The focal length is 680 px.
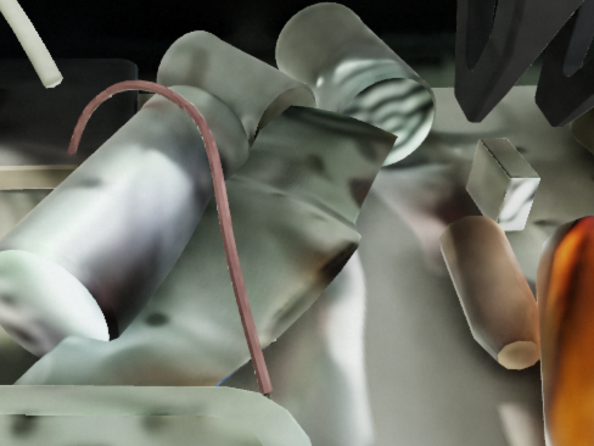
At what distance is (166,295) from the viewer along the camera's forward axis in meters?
0.16

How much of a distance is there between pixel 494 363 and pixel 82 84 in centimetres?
17.2

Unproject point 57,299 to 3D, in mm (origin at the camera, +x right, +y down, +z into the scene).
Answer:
(-52, 16, 145)

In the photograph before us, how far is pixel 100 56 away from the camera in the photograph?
27.5 cm

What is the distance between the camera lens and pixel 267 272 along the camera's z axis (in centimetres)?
17.3

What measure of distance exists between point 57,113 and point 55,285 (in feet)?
0.36

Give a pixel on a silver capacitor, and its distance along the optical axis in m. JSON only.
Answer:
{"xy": [80, 232], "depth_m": 0.144}

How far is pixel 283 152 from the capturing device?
8.34 inches

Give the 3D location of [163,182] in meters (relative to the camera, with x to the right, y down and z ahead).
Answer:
(-0.034, -0.010, 0.167)

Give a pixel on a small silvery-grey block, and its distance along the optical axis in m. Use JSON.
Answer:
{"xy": [502, 169], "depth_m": 0.212}

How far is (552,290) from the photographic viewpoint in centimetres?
16.9

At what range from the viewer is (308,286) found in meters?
0.17

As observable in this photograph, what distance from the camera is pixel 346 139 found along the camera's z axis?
0.711 feet

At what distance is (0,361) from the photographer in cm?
16.0

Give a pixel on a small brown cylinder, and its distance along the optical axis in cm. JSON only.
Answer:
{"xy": [493, 313], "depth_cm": 17.2}
